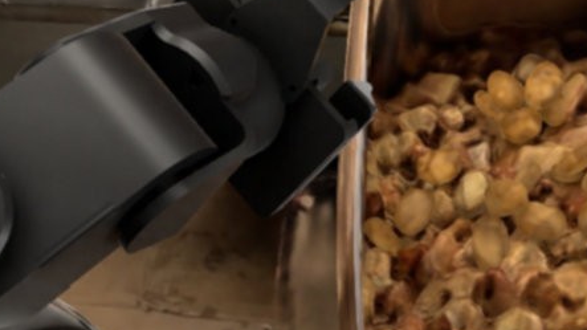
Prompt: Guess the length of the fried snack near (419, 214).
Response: about 3.4 cm

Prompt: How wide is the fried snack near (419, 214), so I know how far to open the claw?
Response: about 2.3 cm

